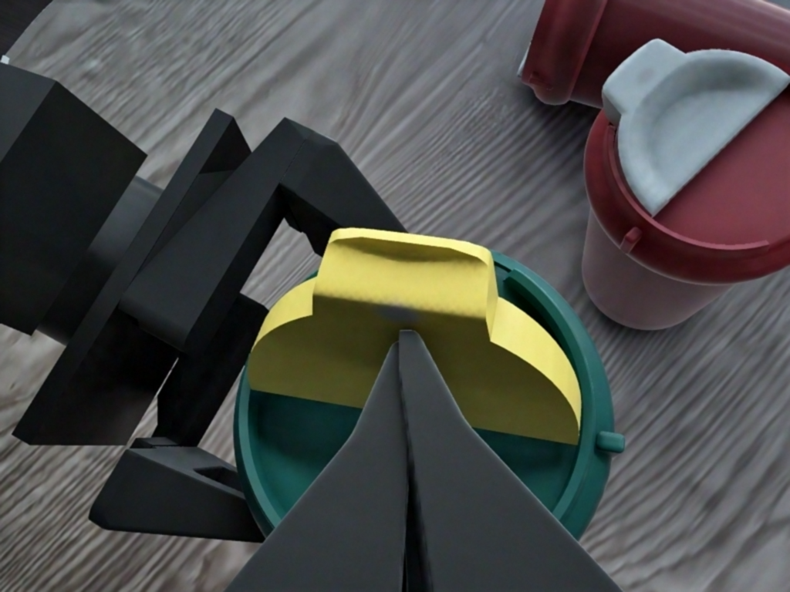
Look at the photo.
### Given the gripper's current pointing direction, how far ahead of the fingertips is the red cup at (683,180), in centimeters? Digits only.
11.7

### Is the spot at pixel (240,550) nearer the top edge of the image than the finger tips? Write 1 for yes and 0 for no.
0

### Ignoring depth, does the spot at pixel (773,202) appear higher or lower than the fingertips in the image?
higher

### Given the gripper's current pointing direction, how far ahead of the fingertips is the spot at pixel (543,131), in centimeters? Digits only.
27.7

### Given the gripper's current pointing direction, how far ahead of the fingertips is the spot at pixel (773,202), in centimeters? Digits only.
11.2

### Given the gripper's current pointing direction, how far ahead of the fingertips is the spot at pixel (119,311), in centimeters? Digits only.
5.4

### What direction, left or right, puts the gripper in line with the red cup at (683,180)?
right

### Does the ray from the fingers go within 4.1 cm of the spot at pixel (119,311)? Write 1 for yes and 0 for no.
0

